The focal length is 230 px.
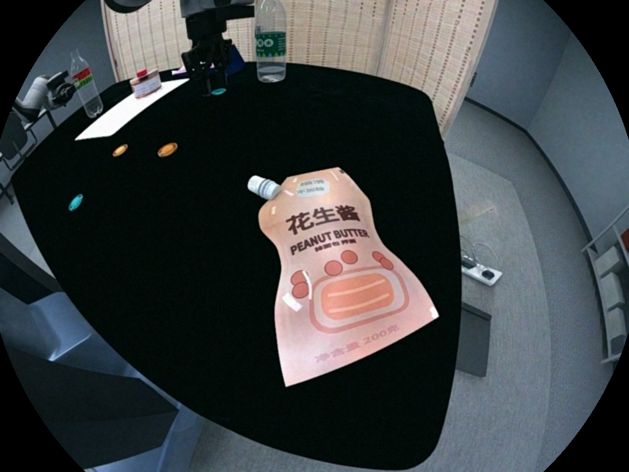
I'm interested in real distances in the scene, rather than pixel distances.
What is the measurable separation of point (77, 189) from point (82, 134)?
309mm

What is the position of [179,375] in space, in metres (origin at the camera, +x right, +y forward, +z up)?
(-0.095, 0.118, -0.097)

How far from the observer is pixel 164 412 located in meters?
0.316

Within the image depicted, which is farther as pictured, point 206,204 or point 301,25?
point 301,25

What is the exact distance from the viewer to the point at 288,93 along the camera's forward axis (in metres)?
0.371

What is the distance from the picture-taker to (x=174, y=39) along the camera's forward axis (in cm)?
60.5

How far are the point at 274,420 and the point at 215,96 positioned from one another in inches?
19.92

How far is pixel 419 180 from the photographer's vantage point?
244 millimetres

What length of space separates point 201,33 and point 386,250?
43.6 cm

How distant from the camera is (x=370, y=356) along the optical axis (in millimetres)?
137

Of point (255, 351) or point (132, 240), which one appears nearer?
point (255, 351)

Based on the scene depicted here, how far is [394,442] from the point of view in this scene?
3.95 inches

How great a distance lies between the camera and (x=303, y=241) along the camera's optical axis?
6.40 inches

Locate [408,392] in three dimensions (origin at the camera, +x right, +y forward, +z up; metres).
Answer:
(0.065, 0.122, -0.109)

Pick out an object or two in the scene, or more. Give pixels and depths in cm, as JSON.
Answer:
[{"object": "pink sauce pouch", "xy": [344, 255], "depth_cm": 14.9}, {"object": "clear water bottle", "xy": [266, 43], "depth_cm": 32.6}, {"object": "white board", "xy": [122, 115], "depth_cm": 34.4}, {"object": "power strip", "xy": [480, 274], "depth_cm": 97.8}, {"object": "round tub", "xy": [153, 85], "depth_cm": 39.7}]

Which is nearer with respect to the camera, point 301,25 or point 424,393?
point 424,393

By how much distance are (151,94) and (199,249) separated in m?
0.560

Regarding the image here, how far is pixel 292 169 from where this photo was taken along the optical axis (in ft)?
0.778
